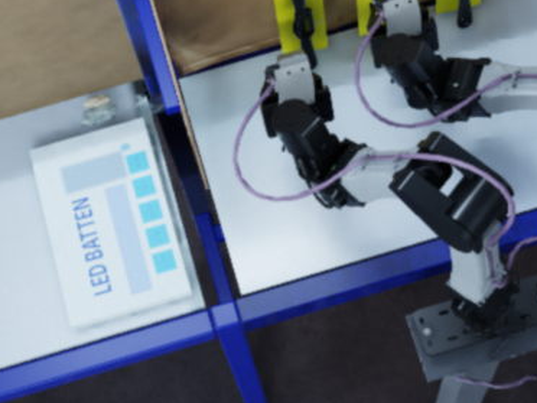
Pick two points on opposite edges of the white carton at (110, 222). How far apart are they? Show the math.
Actual size: about 18.9 cm
Opposite edges: (50, 239), (168, 206)
Size in the image = sqrt((168 - 50)^2 + (239 - 206)^2) = 123 px
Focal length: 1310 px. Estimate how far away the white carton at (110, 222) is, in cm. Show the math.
Distance = focal length * actual size / size in the image = 1310 * 18.9 / 123 = 201.3 cm
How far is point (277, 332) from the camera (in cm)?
272.9
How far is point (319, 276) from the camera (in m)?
2.005
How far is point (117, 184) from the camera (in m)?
2.056
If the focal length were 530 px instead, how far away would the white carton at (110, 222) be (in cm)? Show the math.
Distance = focal length * actual size / size in the image = 530 * 18.9 / 123 = 81.4 cm
